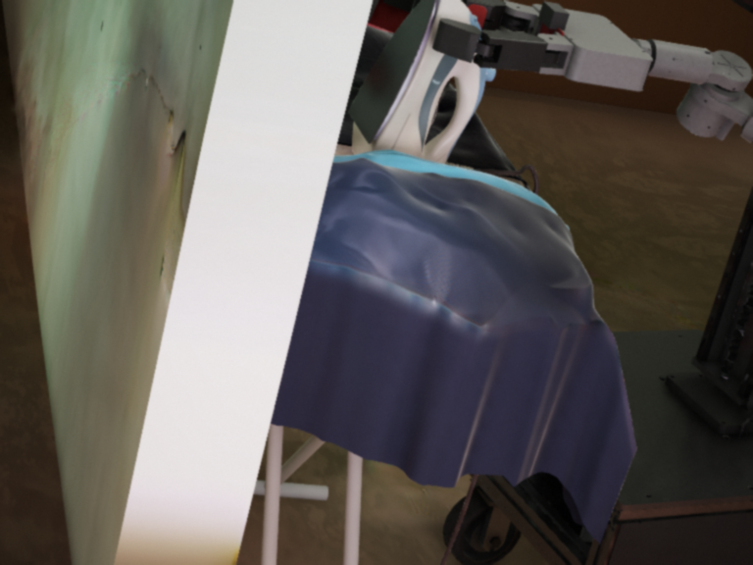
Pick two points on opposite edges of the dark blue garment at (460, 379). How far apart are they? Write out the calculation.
True span ≈ 38.0 cm
Endpoints: (425, 485), (521, 197)
Span in pixels = √((521 − 425)² + (485 − 197)²) = 304 px
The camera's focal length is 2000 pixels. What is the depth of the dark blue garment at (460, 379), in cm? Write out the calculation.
Depth = focal length × true span ÷ span in pixels = 2000 × 38.0 ÷ 304 = 250.0 cm
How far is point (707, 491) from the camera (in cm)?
302.9
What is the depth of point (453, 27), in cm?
248.6
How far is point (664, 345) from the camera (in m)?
3.48
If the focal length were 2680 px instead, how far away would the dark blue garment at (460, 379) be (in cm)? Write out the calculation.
Depth = focal length × true span ÷ span in pixels = 2680 × 38.0 ÷ 304 = 335.0 cm
